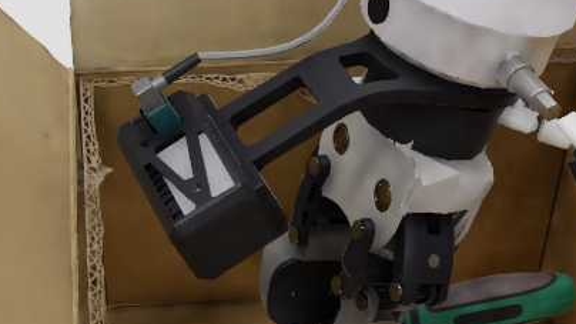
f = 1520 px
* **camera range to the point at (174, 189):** 0.54 metres
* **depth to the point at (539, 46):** 0.56 metres
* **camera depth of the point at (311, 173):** 0.63 metres
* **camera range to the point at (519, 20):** 0.54 metres
